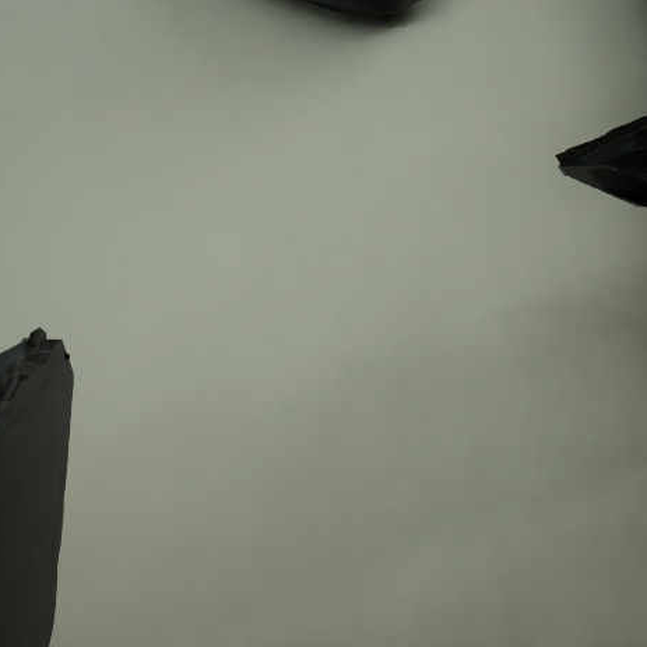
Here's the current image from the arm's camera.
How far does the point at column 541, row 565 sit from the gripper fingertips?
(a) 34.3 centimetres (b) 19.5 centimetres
(b) 19.5 centimetres
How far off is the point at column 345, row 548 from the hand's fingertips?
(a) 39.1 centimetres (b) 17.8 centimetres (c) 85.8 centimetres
(b) 17.8 centimetres
